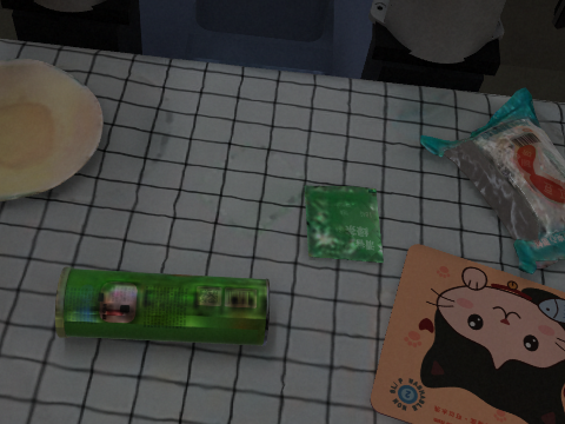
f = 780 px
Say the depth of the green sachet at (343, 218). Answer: 902 mm.
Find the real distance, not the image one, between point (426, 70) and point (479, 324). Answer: 377 mm.
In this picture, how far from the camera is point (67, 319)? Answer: 745 mm.
